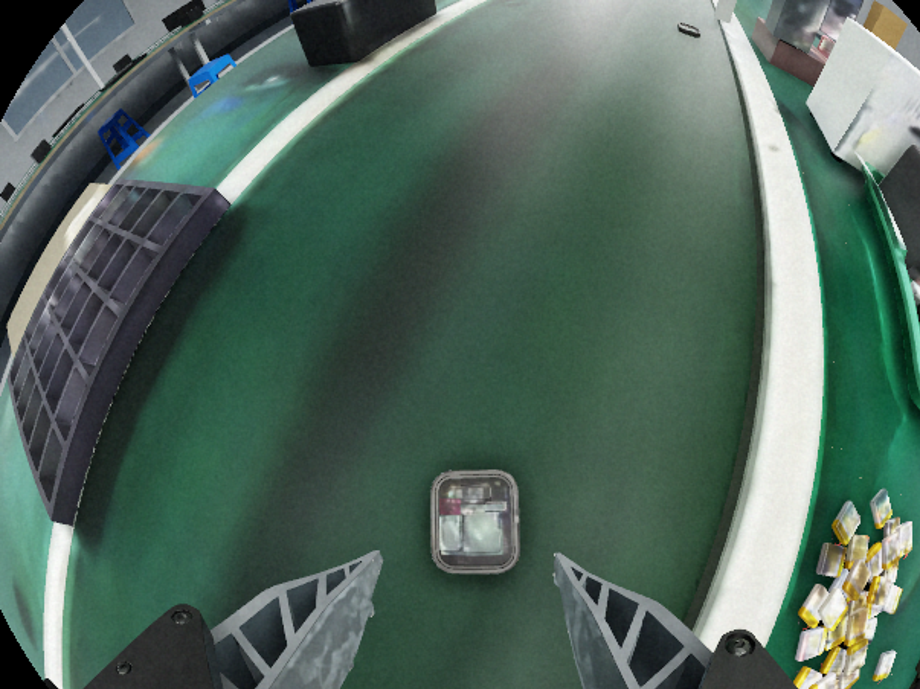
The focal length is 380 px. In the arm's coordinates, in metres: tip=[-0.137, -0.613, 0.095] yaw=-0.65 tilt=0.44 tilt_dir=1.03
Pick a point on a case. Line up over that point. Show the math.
Case: pixel (485, 544)
Going straight down, the gripper lands at: (477, 559)
Error right in the image ≈ 0.003 m
Error up in the image ≈ 0.006 m
Image right, in the arm's axes = (cos(yaw), sin(yaw)) = (cos(-0.65), sin(-0.65)) = (0.796, -0.605)
Image up, in the arm's axes = (-sin(yaw), cos(yaw)) = (0.605, 0.796)
Move = error right × image right + error up × image up = 0.003 × (0.796, -0.605) + 0.006 × (0.605, 0.796) = (0.006, 0.003) m
Target = tip + move = (-0.137, -0.613) + (0.006, 0.003) = (-0.131, -0.610) m
Length of the move = √(0.006² + 0.003²) = 0.007 m
Lined up before moving (within 0.02 m)? 0.007 < 0.02, so yes
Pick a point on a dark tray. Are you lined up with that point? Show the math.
Dark tray: pixel (67, 390)
Going straight down, the gripper lands at: (477, 559)
Error right in the image ≈ -0.331 m
Error up in the image ≈ 0.062 m
Image right, in the arm's axes = (cos(yaw), sin(yaw)) = (cos(-0.65), sin(-0.65)) = (0.796, -0.605)
Image up, in the arm's axes = (-sin(yaw), cos(yaw)) = (0.605, 0.796)
Move = error right × image right + error up × image up = -0.331 × (0.796, -0.605) + 0.062 × (0.605, 0.796) = (-0.226, 0.250) m
Target = tip + move = (-0.137, -0.613) + (-0.226, 0.250) = (-0.363, -0.363) m
Length of the move = √((-0.226)² + 0.250²) = 0.337 m
Lined up (within 0.02 m)? 0.337 ≥ 0.02, so no
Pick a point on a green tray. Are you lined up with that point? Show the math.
Green tray: pixel (913, 334)
Going straight down, the gripper lands at: (477, 559)
Error right in the image ≈ 0.285 m
Error up in the image ≈ 0.091 m
Image right, in the arm's axes = (cos(yaw), sin(yaw)) = (cos(-0.65), sin(-0.65)) = (0.796, -0.605)
Image up, in the arm's axes = (-sin(yaw), cos(yaw)) = (0.605, 0.796)
Move = error right × image right + error up × image up = 0.285 × (0.796, -0.605) + 0.091 × (0.605, 0.796) = (0.282, -0.100) m
Target = tip + move = (-0.137, -0.613) + (0.282, -0.100) = (0.145, -0.713) m
Length of the move = √(0.282² + (-0.100)²) = 0.299 m
Lined up (within 0.02 m)? 0.299 ≥ 0.02, so no
